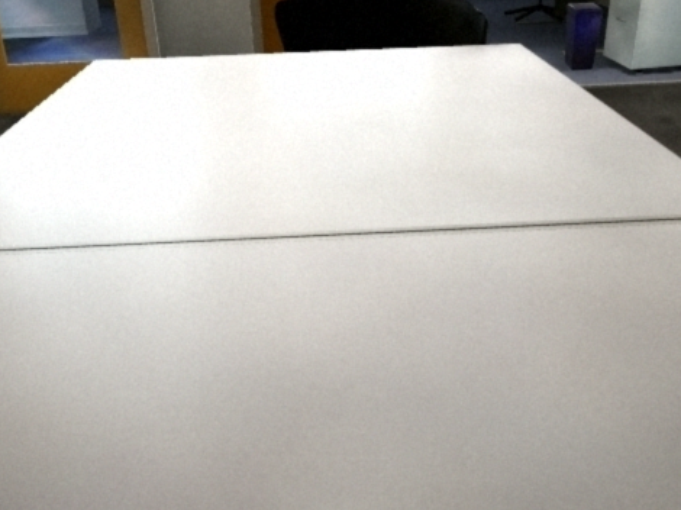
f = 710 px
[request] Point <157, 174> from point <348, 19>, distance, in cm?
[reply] Around 87.5 centimeters
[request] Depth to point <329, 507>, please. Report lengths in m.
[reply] Around 0.332 meters
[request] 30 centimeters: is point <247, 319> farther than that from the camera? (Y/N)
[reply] Y
